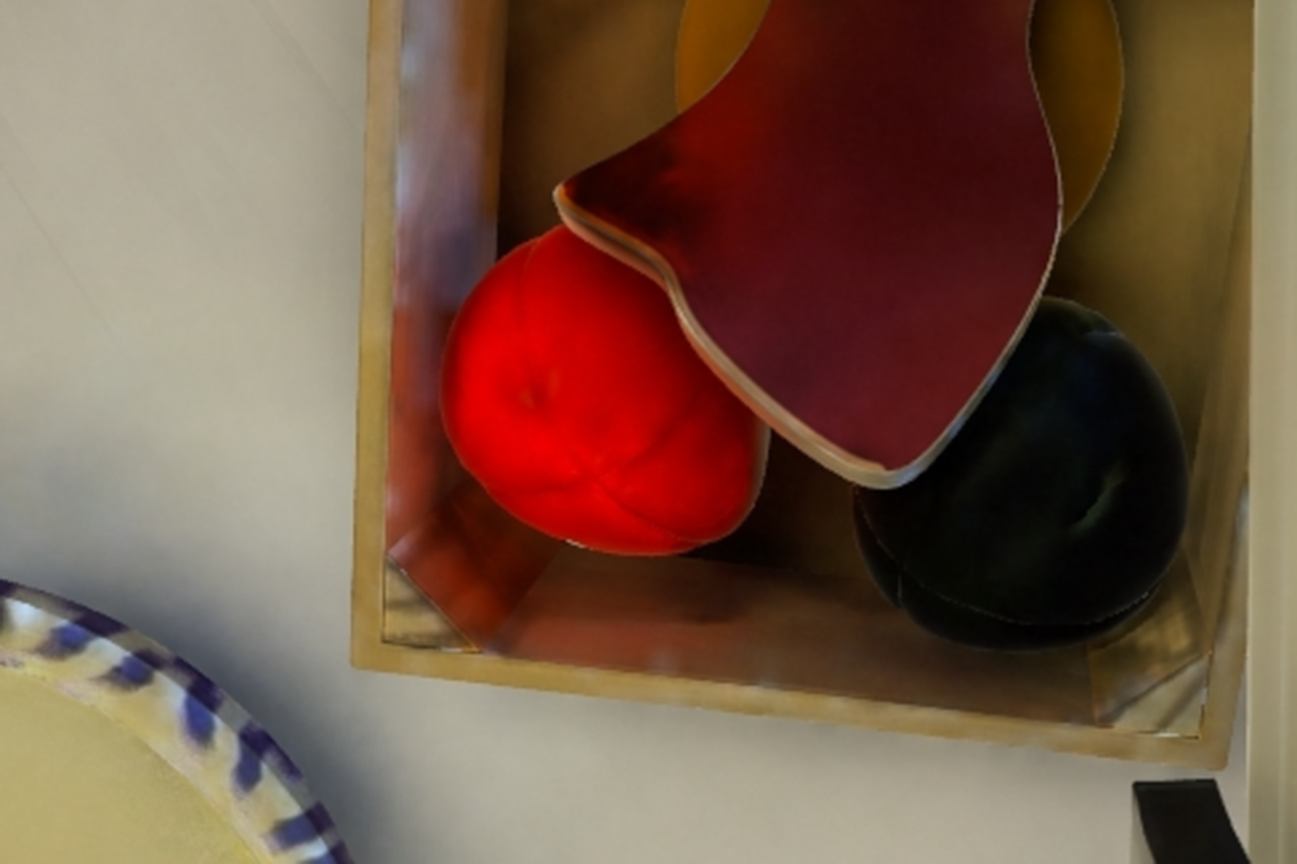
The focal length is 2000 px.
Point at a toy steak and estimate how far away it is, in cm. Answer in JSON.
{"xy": [857, 89], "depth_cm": 28.6}
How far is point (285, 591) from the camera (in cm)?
35.9
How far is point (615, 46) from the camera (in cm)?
32.5
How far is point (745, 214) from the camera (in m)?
0.283
